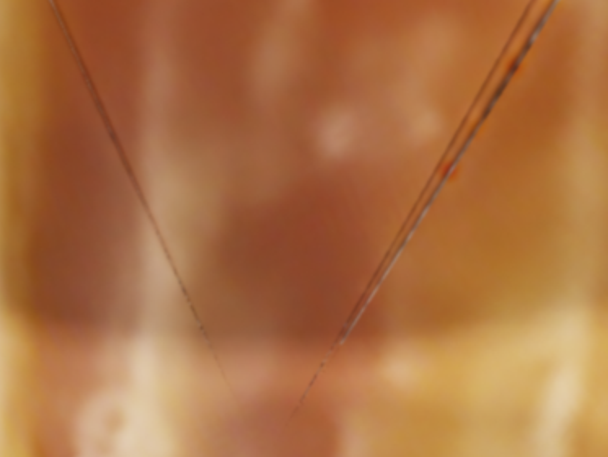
**Question:** Estimate, in the real 3D scene, the distance from the surface at [66, 415] to the surface at [147, 433].
**Answer:** about 0.2 in

**Question:** The surface at [276, 341] is how far from the camera?
**Answer:** about 2.6 in

**Question:** How far from the camera would you say the surface at [75, 275] is?
**Answer:** about 2.6 in

**Question:** What's the depth to the surface at [214, 343]?
**Answer:** about 2.6 in

**Question:** Could you estimate how far the surface at [341, 330] is from the camera?
**Answer:** about 2.6 in

**Question:** Give me the depth of the surface at [147, 433].
**Answer:** about 2.7 in

**Question:** How much distance separates the camera from the surface at [299, 87]?
**Answer:** about 2.4 in

